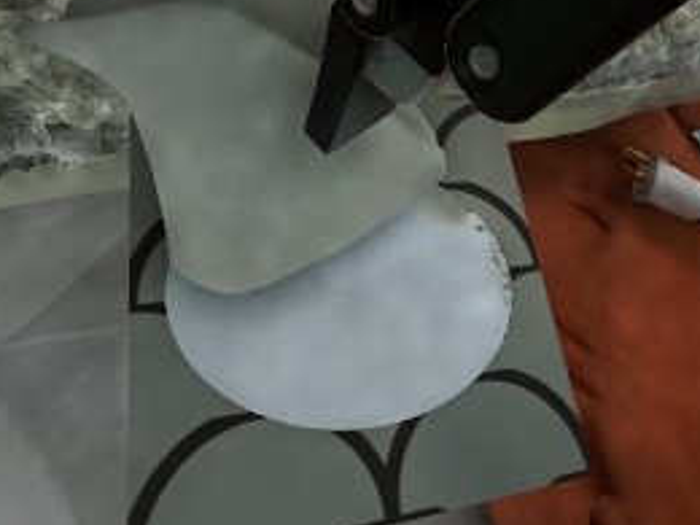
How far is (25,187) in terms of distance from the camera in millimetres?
171

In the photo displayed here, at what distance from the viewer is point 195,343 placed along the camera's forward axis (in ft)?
0.40

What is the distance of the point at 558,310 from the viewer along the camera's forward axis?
26.8 cm

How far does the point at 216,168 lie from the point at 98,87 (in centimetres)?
6.6

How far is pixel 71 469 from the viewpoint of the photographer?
225 millimetres

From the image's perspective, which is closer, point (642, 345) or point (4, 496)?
point (4, 496)

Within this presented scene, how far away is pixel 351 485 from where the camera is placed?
0.12 m

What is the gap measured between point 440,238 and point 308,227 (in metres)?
0.04

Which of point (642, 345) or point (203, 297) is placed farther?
point (642, 345)

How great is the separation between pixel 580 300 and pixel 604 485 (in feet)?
0.29

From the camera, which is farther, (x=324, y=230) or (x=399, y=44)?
(x=324, y=230)

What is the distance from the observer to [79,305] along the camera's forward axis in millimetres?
235

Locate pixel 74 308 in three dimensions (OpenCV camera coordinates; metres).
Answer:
(-0.120, 0.018, 0.234)

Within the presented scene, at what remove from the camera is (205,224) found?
119 millimetres

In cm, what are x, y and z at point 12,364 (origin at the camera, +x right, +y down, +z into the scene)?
(-14.2, 4.1, 23.0)

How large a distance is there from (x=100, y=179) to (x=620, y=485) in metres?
0.26

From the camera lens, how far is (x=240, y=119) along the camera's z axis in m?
0.12
